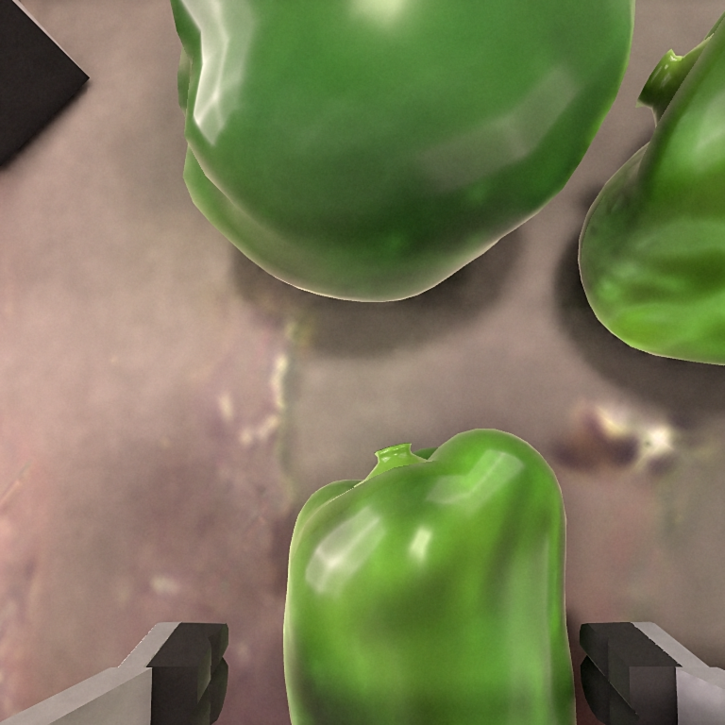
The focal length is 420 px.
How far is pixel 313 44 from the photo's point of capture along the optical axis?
0.226 feet

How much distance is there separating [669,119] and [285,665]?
15.1 cm

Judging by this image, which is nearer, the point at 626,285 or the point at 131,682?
the point at 131,682

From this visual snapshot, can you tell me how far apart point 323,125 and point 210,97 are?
0.90 inches

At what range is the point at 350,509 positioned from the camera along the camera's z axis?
93 mm

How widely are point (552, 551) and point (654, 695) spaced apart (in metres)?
0.027

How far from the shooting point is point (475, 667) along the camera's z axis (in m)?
0.079

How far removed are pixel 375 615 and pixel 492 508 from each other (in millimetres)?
32

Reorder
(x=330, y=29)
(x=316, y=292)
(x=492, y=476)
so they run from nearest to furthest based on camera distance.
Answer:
(x=330, y=29)
(x=492, y=476)
(x=316, y=292)

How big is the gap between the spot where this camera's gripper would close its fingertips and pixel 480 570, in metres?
0.029

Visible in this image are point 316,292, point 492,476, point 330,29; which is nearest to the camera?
point 330,29

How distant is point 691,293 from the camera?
9.2 centimetres

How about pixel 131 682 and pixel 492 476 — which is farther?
pixel 492 476

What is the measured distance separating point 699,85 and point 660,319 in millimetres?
48

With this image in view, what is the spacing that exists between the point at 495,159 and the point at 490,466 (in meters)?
0.063

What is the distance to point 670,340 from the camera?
10.3 cm

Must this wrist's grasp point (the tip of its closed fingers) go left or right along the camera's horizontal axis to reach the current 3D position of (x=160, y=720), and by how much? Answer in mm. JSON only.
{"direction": "left", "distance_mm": 46}

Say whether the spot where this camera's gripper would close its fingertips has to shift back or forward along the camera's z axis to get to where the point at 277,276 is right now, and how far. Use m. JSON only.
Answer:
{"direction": "forward", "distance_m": 0.025}

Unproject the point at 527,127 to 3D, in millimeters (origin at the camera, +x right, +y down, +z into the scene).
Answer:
(30, -43, 76)

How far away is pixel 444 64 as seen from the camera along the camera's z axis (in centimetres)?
6.9

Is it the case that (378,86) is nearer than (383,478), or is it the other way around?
(378,86)

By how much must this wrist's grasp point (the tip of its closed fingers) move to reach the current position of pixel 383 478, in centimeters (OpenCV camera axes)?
(-0.4, -3.8, 0.3)

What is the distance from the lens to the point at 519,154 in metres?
0.079

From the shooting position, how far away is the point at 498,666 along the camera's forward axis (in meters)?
0.080

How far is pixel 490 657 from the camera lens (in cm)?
8.0

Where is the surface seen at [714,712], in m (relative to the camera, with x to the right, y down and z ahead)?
(0.059, 0.059, 0.070)

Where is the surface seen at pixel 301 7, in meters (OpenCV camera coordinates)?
(-0.010, -0.058, 0.068)
